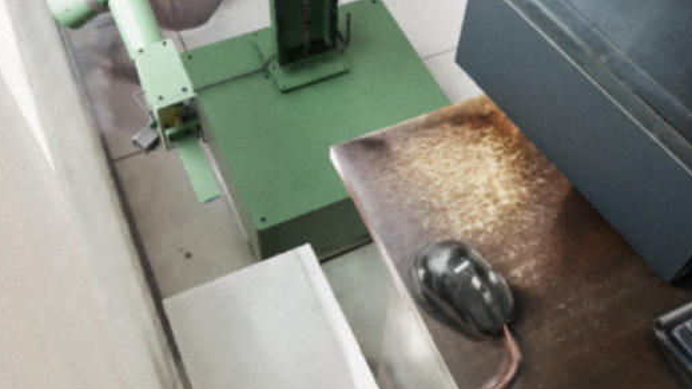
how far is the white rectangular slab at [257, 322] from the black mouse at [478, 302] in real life 0.442 meters.
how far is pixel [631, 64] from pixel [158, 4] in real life 1.487 meters.
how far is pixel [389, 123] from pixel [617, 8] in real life 0.792 meters.
